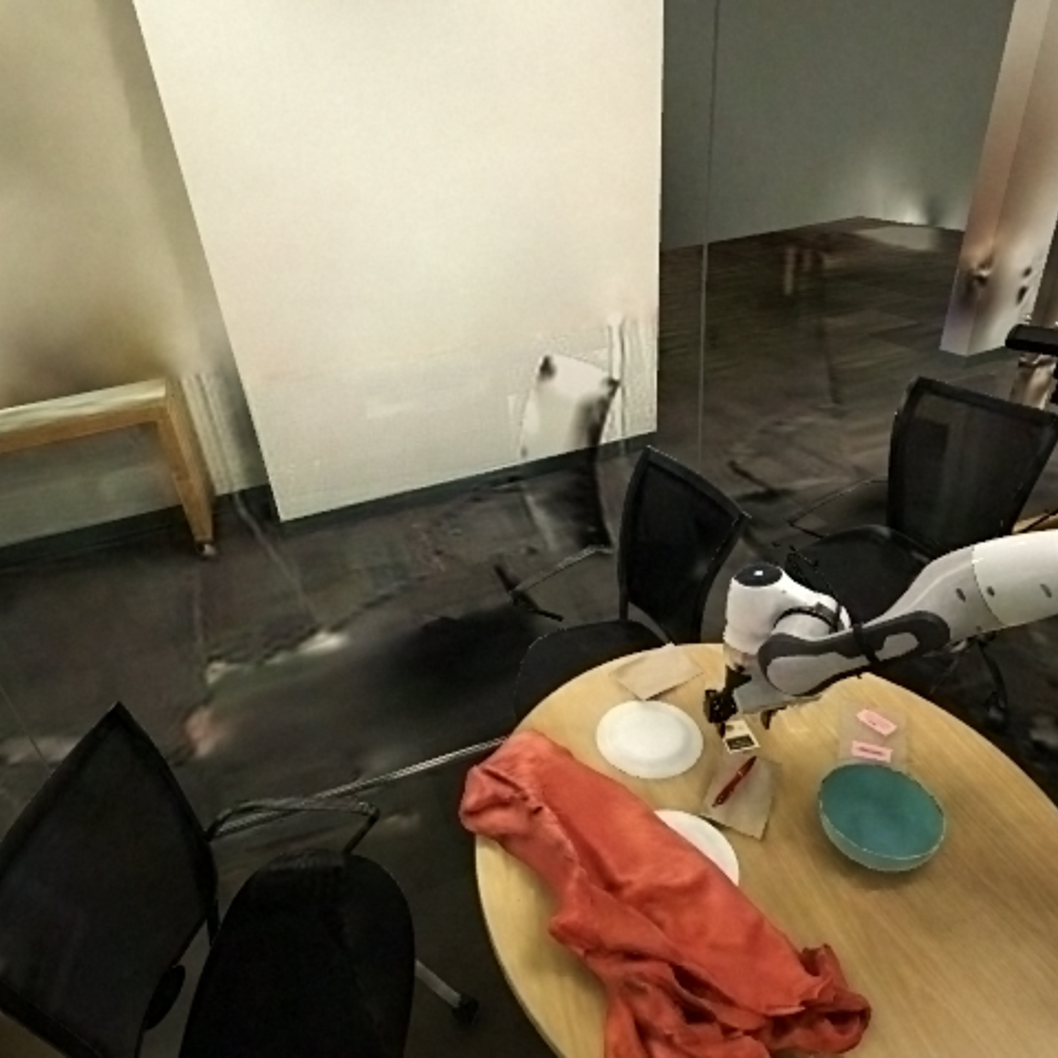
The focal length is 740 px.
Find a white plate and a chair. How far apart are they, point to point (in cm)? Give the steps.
White plate: pixel (627, 743), depth ≈ 133.7 cm
Chair: pixel (311, 920), depth ≈ 137.3 cm
Difference across the image ≈ 67.3 cm
Depth difference = 137.3 - 133.7 = 3.6 cm
Total distance = √(difference across the image² + depth difference²) = √(67.3² + 3.6²) = 67.4 cm
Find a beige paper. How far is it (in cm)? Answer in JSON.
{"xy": [638, 675], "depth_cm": 149.7}
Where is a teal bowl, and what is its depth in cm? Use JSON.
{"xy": [900, 825], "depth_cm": 114.9}
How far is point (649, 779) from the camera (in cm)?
127.9
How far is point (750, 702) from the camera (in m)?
1.16
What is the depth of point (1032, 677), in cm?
235.3
